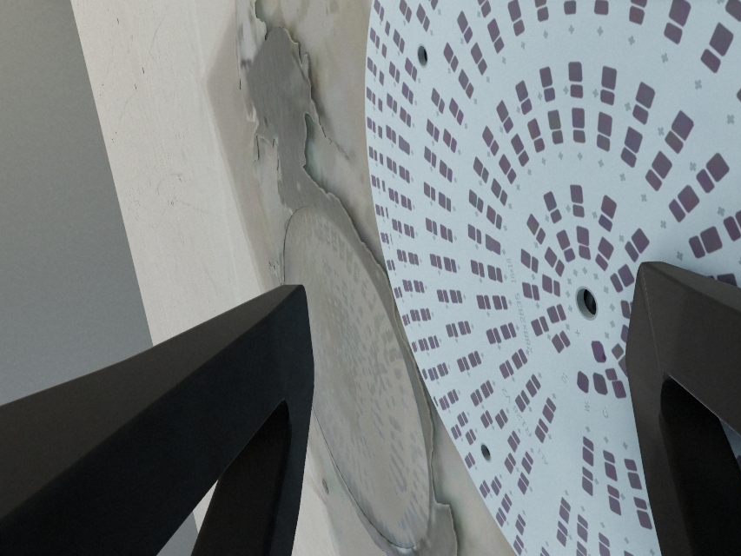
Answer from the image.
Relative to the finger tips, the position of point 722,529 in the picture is lower.
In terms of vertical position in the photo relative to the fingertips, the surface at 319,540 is further down.
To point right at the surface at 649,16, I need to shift 0.019 metres right and 0.034 metres up.
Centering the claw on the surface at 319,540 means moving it 0.072 metres left and 0.285 metres down.
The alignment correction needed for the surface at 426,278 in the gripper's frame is 0.006 metres left and 0.025 metres down.
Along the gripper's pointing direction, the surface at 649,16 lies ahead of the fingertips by 0.007 metres.
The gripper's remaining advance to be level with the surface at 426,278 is 0.051 metres.
